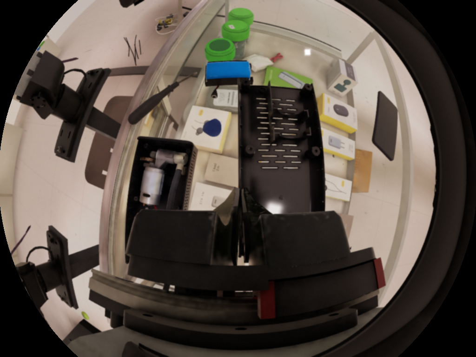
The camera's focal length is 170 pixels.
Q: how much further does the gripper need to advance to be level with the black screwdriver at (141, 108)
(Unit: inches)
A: 5.1 inches.
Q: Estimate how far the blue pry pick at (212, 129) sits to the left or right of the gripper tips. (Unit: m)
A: Left 0.039 metres.
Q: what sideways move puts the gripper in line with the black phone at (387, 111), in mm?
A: Right 335 millimetres.
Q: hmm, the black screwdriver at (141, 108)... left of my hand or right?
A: Left.
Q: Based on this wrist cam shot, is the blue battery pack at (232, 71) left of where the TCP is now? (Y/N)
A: Y.
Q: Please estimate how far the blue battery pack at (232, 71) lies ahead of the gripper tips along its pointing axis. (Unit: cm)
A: 17.9 centimetres.
